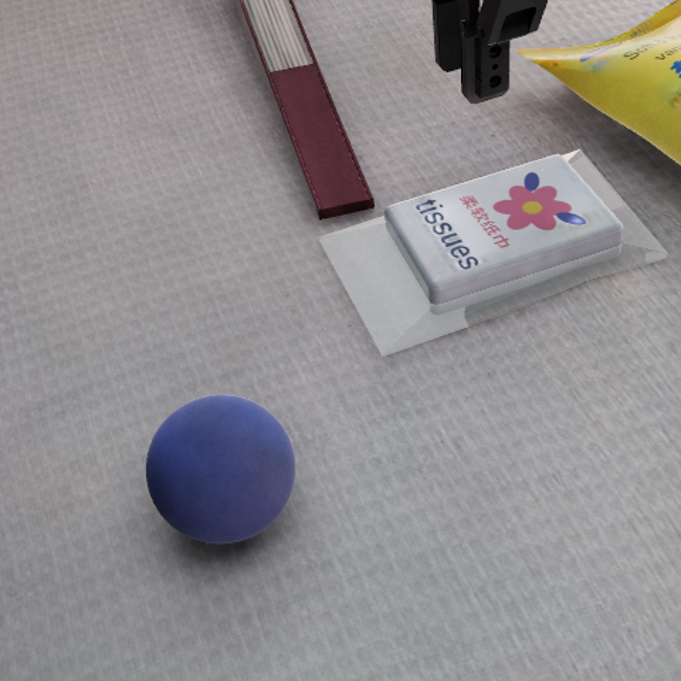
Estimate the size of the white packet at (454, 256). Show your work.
Actual size ≈ 15.7 cm
Edge pixels: (347, 294), (622, 198)
Size in pixels = √((622 − 347)² + (294 − 198)²) = 291 px
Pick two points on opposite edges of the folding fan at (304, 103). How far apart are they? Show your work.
Actual size ≈ 3.5 cm
Edge pixels: (278, 114), (330, 93)
Size in pixels = √((330 − 278)² + (114 − 93)²) = 56 px
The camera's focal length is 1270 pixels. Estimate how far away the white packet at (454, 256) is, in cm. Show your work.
Distance from the camera = focal length × actual size ÷ size in pixels = 1270 × 15.7 ÷ 291 = 68.5 cm
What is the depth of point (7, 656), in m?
0.507
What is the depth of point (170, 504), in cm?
50.6
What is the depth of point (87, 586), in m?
0.528
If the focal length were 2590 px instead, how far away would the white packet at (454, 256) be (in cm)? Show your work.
Distance from the camera = focal length × actual size ÷ size in pixels = 2590 × 15.7 ÷ 291 = 139.7 cm
